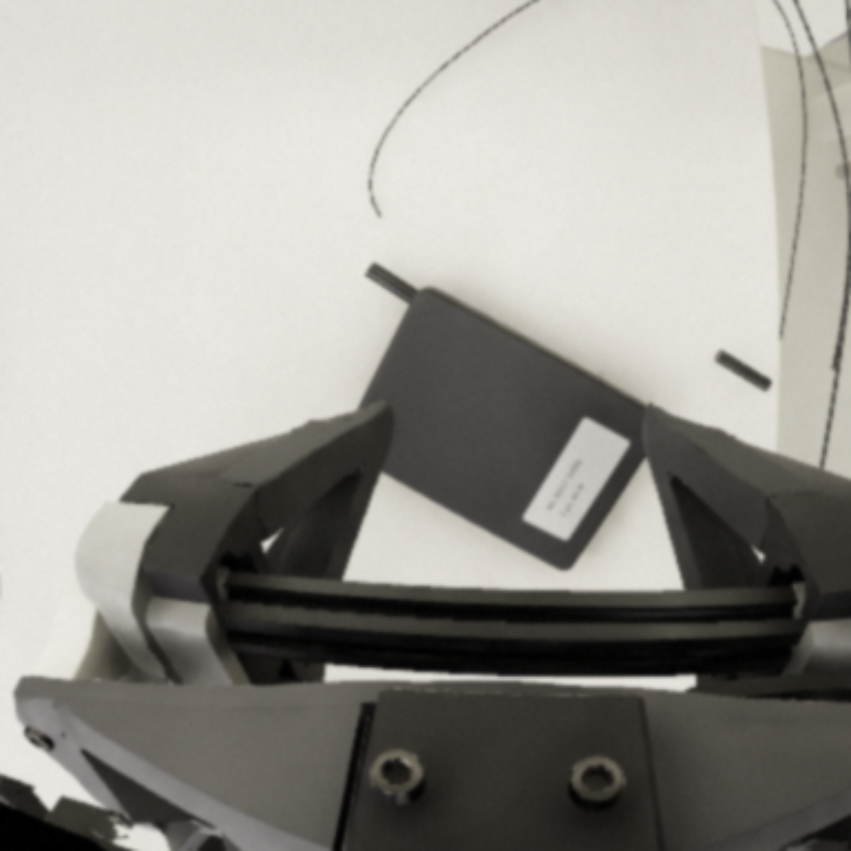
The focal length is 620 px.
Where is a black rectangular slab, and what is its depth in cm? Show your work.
Location: (509, 401)
Edges: (380, 363), (620, 497)
Apparent span = √((620 - 380)² + (497 - 363)²) = 275 px
Real span ≈ 9.6 cm
Depth = focal length × real span / apparent span = 620 × 9.6 / 275 = 21.6 cm
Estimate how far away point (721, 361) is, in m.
0.211
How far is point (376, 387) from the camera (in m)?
0.208
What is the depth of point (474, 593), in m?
0.090
